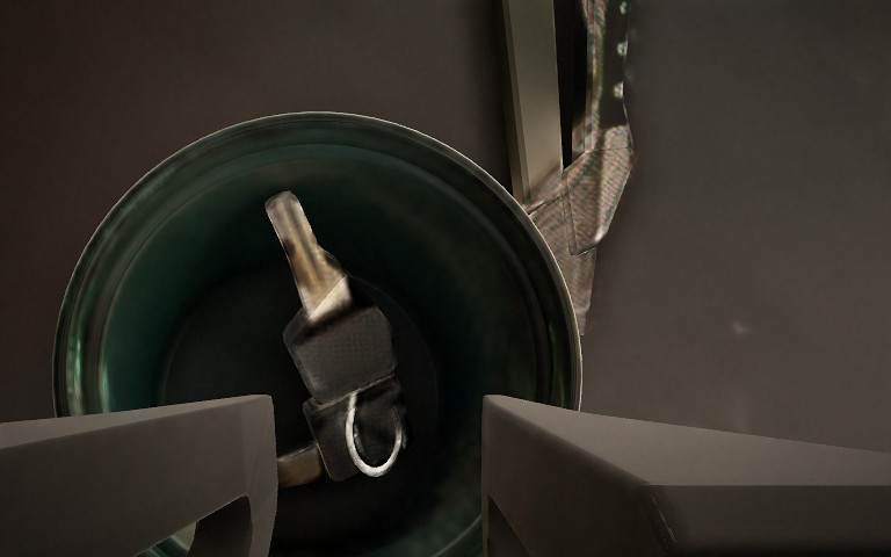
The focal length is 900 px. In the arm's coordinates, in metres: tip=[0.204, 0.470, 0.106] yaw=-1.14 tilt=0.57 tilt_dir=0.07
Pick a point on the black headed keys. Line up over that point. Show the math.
Black headed keys: at (327, 325)
Going straight down, the gripper lands at: (322, 465)
Gap right in the image: about -0.002 m
Gap up in the image: about 0.024 m
Image right, in the arm's axes = (cos(yaw), sin(yaw)) = (cos(-1.14), sin(-1.14)) = (0.418, -0.909)
Image up, in the arm's axes = (-sin(yaw), cos(yaw)) = (0.909, 0.418)
Move = gap right * image right + gap up * image up = -0.002 * (0.418, -0.909) + 0.024 * (0.909, 0.418) = (0.021, 0.012) m
Target = tip + move = (0.204, 0.470) + (0.021, 0.012) = (0.225, 0.482) m
Length of the move = sqrt(0.021^2 + 0.012^2) = 0.024 m
Lined up before moving (within 0.02 m)? 0.024 >= 0.02, so no
